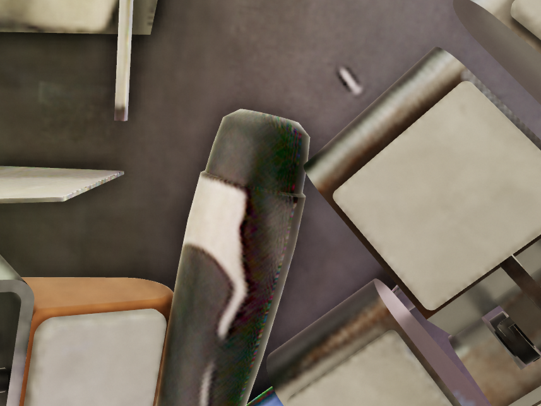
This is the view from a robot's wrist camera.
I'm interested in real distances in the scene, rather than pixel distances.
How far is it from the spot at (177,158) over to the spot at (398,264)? I'd say 6.7 centimeters.
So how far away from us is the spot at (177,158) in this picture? Looks like 12.0 centimeters.
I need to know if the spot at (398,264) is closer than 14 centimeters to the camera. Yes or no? Yes.
